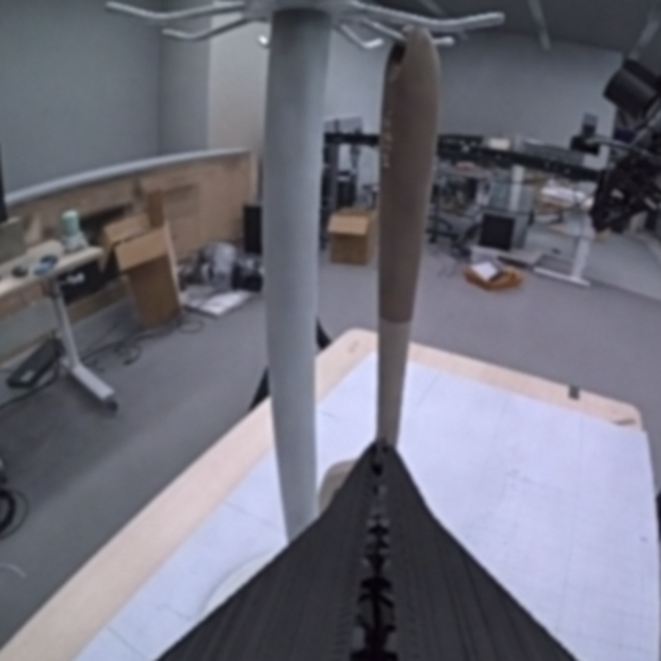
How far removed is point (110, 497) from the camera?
47.30 inches

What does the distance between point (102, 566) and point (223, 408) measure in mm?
1272

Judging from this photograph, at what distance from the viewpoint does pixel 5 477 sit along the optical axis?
118.8cm

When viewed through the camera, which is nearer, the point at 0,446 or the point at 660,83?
the point at 660,83

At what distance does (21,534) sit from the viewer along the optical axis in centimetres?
102.0

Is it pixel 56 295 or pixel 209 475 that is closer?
pixel 209 475

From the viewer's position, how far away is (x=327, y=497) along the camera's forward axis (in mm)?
247

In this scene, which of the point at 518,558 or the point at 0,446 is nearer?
the point at 518,558

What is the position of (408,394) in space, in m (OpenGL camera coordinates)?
(0.119, -0.097, -0.638)

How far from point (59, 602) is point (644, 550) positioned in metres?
0.661

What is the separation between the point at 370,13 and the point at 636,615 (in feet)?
1.666

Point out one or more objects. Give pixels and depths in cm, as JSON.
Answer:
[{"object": "white utensil stand", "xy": [298, 145], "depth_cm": 12.0}]

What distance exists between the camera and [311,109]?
0.381ft

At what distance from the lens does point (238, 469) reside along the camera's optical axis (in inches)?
20.61

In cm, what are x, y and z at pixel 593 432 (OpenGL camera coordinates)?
(39.7, -15.0, -54.5)

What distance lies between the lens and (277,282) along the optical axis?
5.53 inches

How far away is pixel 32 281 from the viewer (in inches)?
48.67

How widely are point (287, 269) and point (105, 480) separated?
1.460m
